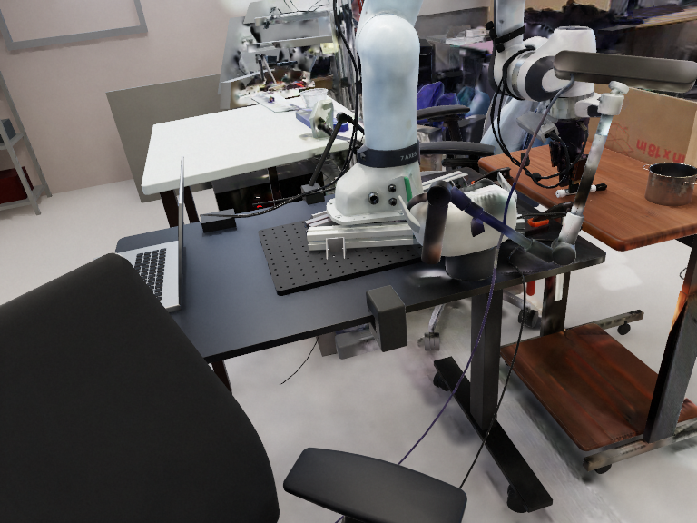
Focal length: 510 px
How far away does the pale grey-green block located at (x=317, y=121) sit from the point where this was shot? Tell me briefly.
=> Maybe 1.637 m.
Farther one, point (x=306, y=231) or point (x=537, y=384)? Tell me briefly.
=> Point (x=537, y=384), I'd say.
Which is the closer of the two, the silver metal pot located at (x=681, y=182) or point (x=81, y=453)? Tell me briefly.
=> It looks like point (x=81, y=453) is nearer.
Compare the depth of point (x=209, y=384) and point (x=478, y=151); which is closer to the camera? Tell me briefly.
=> Point (x=209, y=384), it seems.
